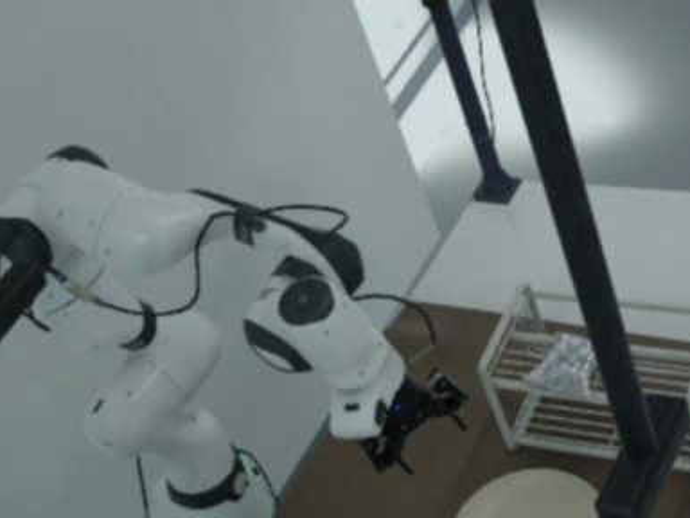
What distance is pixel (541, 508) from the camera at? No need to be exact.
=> 2.1 metres
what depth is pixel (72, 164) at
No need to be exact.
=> 2.0 metres
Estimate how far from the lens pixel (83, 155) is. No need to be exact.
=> 2.1 metres
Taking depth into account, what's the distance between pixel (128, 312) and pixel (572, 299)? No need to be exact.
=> 0.6 metres
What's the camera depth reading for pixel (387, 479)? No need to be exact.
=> 2.3 metres
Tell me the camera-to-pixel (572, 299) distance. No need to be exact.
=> 2.2 metres
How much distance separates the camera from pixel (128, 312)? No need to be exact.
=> 2.1 metres
